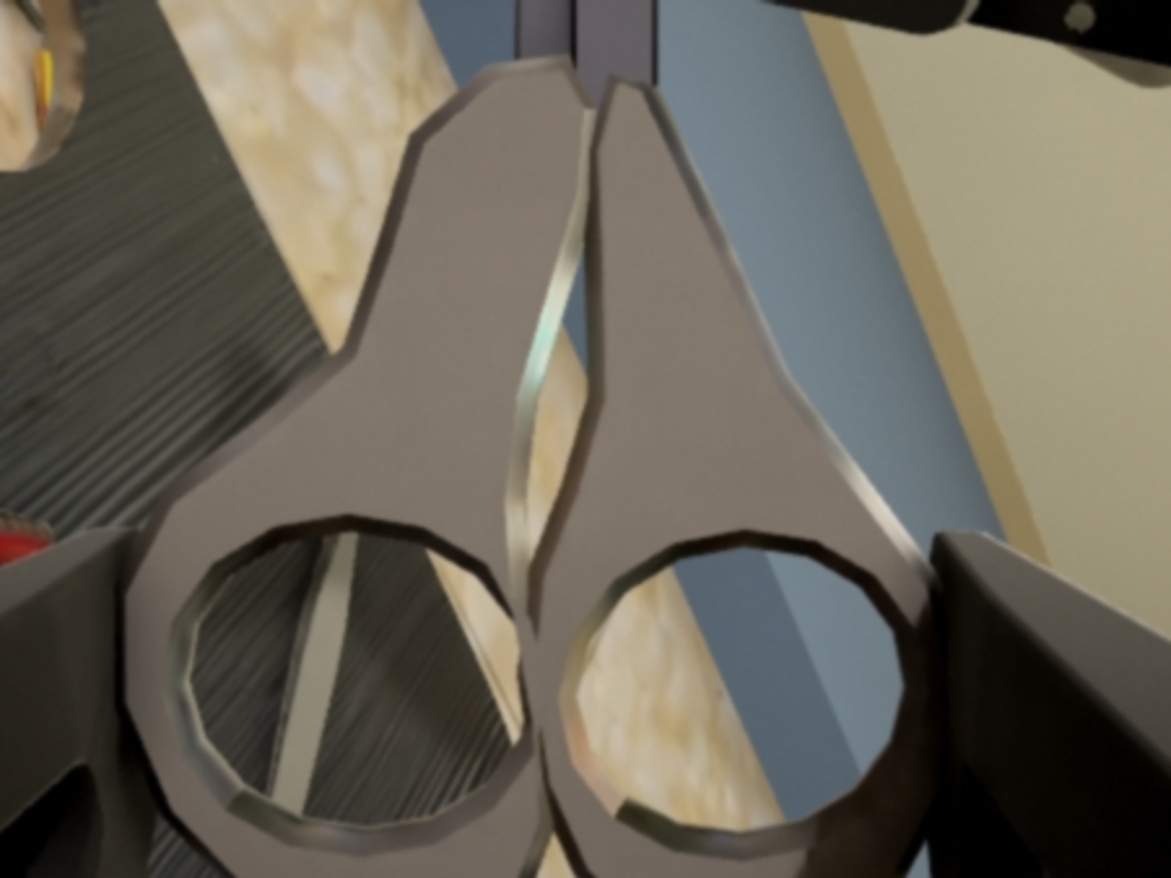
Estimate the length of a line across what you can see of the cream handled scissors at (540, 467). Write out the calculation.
Physical size ≈ 3.5 cm
Edge pixels: (192, 467), (858, 467)
Size in the image = 858 − 192 = 666 px
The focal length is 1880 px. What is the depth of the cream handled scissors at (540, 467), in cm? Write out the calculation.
Distance = focal length × physical size / size in the image = 1880 × 3.5 / 666 = 9.9 cm
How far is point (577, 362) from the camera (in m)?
1.313
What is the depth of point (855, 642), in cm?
149.2
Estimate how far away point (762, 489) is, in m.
0.100
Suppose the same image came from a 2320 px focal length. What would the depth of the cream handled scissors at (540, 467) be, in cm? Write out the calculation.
Distance = focal length × physical size / size in the image = 2320 × 3.5 / 666 = 12.2 cm
